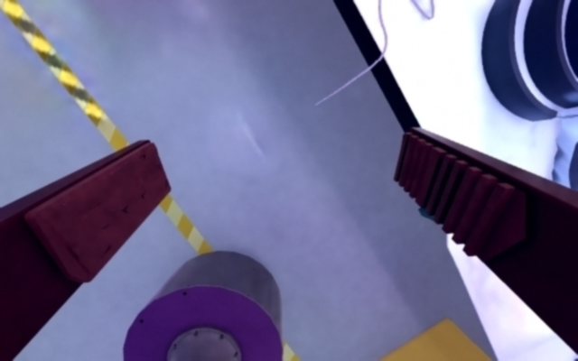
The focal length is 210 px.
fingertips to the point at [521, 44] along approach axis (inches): 8
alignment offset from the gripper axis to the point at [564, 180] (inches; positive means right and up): (13, -3)
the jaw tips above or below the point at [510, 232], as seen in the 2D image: above
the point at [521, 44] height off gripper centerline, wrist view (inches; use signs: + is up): 2
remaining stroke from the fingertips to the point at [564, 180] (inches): 5
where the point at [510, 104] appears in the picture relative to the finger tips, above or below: above
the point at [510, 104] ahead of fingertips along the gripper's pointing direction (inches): 7
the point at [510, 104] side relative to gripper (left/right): right
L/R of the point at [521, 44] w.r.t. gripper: right
